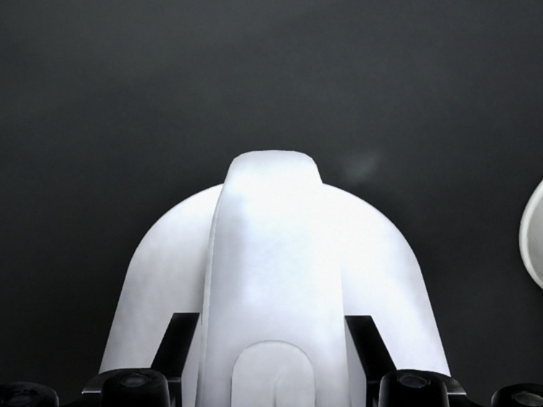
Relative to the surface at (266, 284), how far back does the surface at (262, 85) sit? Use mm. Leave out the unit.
107
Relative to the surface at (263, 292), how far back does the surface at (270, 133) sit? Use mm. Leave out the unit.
118
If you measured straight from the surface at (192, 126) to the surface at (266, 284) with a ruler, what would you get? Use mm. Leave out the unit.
128
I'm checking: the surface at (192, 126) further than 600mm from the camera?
No.
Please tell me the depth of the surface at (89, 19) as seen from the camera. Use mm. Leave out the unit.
224
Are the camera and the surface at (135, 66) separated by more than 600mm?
No.
